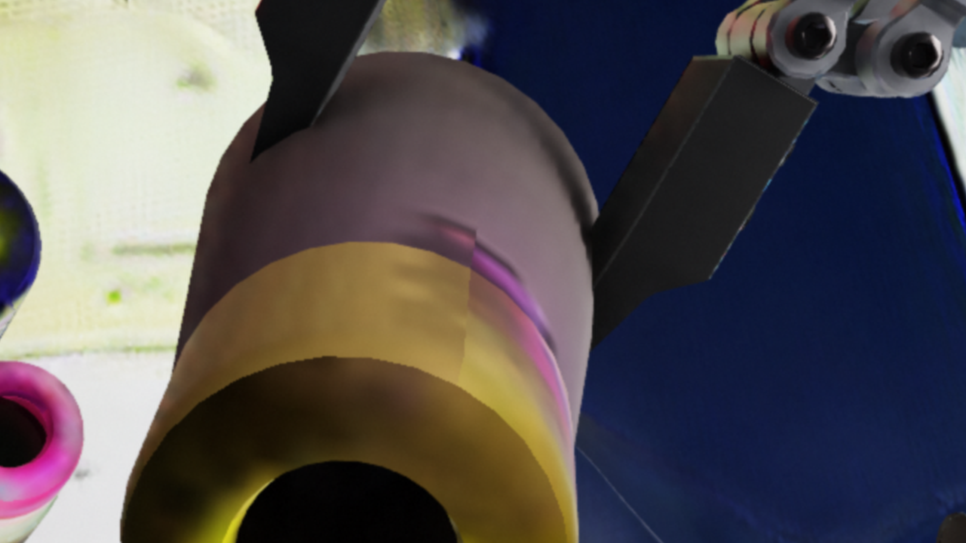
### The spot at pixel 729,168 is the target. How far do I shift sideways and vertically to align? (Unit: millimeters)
right by 37 / up by 19

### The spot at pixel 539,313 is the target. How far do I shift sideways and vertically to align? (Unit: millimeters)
right by 10 / up by 11

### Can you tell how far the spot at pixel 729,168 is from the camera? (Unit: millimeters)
142

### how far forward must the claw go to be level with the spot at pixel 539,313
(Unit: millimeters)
21

